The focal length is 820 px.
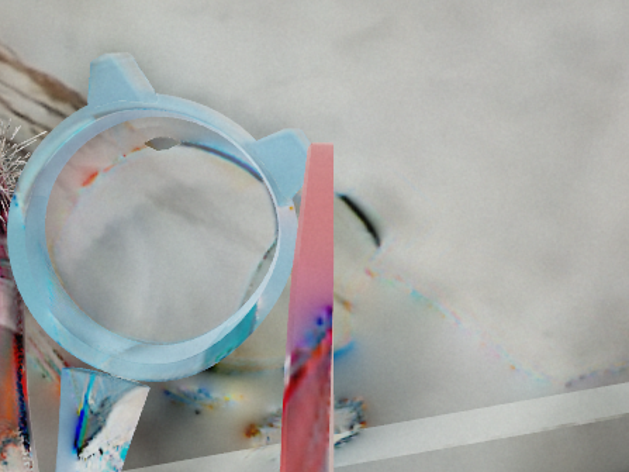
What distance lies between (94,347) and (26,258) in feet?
0.13

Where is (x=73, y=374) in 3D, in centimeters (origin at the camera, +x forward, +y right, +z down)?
(29.3, -8.5, 4.9)

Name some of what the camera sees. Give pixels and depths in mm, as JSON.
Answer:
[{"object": "thin red slab", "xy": [311, 328], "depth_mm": 116}, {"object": "light blue strainer", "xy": [124, 250], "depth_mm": 327}]

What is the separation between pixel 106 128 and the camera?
31.1cm

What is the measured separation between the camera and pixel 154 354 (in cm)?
30.4

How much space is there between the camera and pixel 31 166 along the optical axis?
0.29 metres

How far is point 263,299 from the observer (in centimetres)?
29.2

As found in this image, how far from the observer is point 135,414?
11.56 inches

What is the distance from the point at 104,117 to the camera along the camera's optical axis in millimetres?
293

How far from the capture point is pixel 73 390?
29.3 centimetres

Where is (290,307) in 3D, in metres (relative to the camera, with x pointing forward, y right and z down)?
(0.120, -0.003, 0.011)

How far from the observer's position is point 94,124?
0.30 meters
